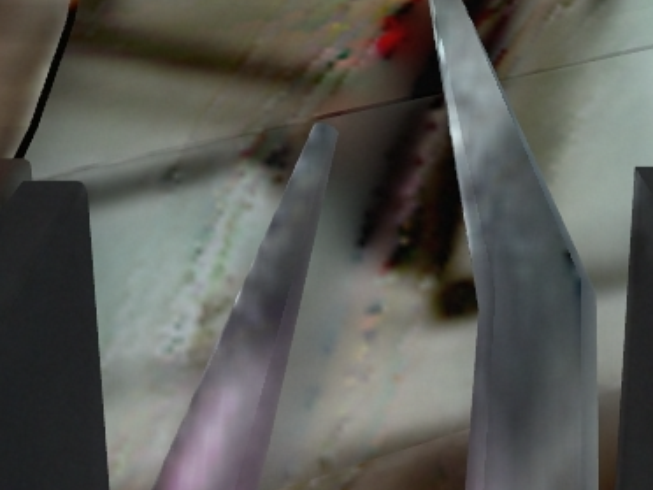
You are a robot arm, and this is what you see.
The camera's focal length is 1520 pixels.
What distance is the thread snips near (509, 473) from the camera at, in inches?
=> 3.3 inches from the camera.
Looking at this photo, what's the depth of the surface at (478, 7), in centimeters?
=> The depth is 14.5 centimeters.
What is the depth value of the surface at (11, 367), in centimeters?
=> Its depth is about 5.9 centimeters.
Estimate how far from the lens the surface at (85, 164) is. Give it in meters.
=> Close to 0.140 meters.
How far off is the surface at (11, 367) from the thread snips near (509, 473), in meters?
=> Estimated: 0.035 meters.
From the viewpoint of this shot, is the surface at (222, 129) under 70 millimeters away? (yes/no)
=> No
